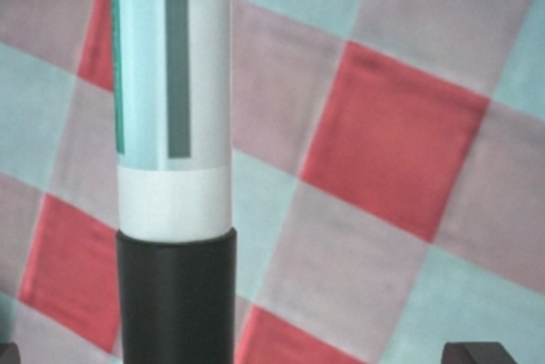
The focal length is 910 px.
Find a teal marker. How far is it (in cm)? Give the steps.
Position in the image: (165, 144)
Opposite edges: (115, 121), (231, 121)
Span in pixels = 231 - 115 = 116 px
True span ≈ 1.5 cm
Depth = focal length · true span / span in pixels = 910 · 1.5 / 116 = 11.8 cm
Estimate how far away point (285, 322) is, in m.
0.267
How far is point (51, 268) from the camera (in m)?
0.304
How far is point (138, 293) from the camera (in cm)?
11.6
